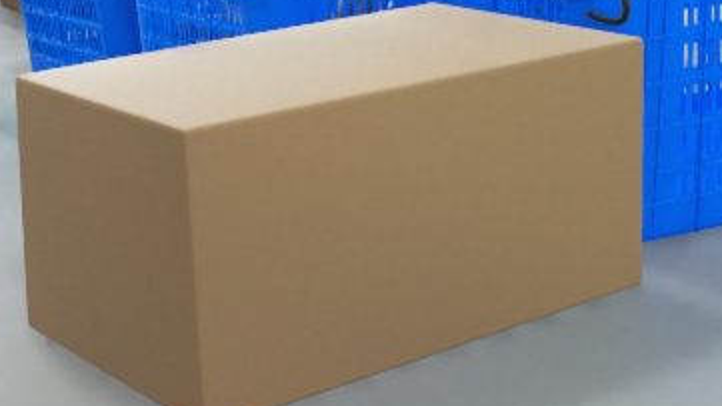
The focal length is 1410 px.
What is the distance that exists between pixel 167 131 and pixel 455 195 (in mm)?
230

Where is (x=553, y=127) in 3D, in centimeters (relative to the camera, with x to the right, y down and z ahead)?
(14.5, -5.7, 106.1)

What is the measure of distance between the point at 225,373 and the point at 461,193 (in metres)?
0.219

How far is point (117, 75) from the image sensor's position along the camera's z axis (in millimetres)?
1051

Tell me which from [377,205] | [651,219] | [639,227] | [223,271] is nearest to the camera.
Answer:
[223,271]

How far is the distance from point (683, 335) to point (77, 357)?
1.497ft

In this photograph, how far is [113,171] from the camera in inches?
37.81

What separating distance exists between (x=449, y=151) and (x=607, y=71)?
16.6 cm

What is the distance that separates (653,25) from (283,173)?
0.434 meters

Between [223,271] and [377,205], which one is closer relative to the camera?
[223,271]

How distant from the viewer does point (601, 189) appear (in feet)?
3.634

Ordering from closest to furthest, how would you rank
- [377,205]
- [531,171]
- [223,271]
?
[223,271]
[377,205]
[531,171]

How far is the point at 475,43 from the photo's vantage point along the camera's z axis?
110.1cm

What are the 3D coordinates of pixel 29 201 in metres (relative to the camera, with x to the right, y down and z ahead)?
(-0.256, -0.002, 1.089)

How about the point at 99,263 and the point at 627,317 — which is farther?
the point at 627,317

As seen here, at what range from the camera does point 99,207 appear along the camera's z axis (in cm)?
98.6

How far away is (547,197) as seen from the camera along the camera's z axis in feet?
3.515

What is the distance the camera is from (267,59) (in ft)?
3.522

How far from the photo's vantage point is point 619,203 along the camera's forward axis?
44.26 inches

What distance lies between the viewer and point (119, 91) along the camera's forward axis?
0.995 m

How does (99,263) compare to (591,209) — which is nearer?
(99,263)

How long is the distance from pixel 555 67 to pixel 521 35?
8.5 cm

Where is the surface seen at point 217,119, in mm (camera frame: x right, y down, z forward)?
(-91, -53, 895)
